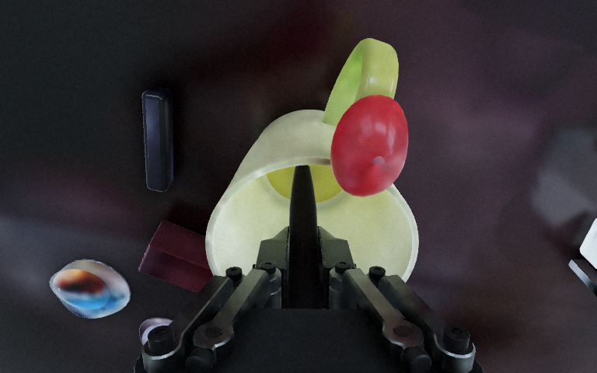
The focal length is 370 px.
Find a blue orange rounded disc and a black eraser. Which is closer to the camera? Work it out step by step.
Blue orange rounded disc: pixel (95, 278), depth ≈ 29.8 cm
Black eraser: pixel (161, 166), depth ≈ 23.0 cm
Compare the depths: 23.0 < 29.8
Closer to the camera: black eraser
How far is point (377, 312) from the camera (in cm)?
11.1
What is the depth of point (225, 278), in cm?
12.9
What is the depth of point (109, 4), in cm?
20.2
